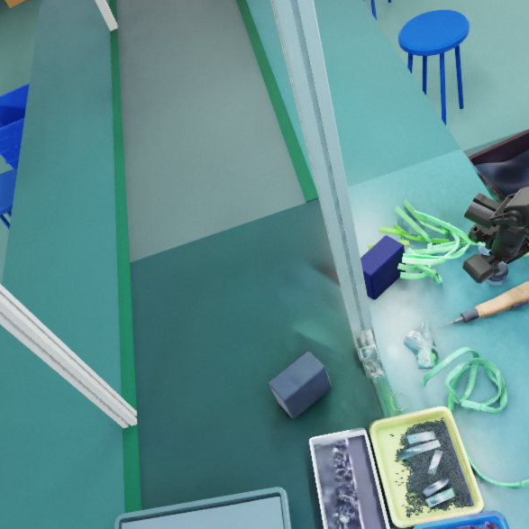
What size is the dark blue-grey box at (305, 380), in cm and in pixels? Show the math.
Real size ≈ 14.0 cm
Endpoints: (279, 402), (324, 365)
Size in pixels = √((324 − 279)² + (402 − 365)²) = 58 px
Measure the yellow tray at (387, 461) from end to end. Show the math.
Real size ≈ 23.0 cm
Endpoints: (412, 412), (439, 519)
Size in pixels = √((439 − 412)² + (519 − 412)²) = 110 px
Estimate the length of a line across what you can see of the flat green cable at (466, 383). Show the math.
Real size ≈ 15.7 cm
Endpoints: (442, 360), (497, 413)
Size in pixels = √((497 − 442)² + (413 − 360)²) = 76 px
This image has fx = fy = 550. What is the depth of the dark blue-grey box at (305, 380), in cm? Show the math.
Distance = focal length × real size / size in pixels = 550 × 14.0 / 58 = 132.8 cm
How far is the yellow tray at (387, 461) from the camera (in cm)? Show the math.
Distance = focal length × real size / size in pixels = 550 × 23.0 / 110 = 115.0 cm
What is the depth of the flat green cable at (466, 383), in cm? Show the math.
Distance = focal length × real size / size in pixels = 550 × 15.7 / 76 = 113.6 cm
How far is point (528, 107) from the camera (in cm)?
263.2
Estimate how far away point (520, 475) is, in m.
1.103
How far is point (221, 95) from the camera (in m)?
2.160
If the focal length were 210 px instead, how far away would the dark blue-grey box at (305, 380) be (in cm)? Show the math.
Distance = focal length × real size / size in pixels = 210 × 14.0 / 58 = 50.7 cm
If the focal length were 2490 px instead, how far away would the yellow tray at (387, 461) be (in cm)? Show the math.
Distance = focal length × real size / size in pixels = 2490 × 23.0 / 110 = 520.6 cm
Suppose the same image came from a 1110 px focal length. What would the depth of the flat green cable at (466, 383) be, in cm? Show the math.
Distance = focal length × real size / size in pixels = 1110 × 15.7 / 76 = 229.3 cm
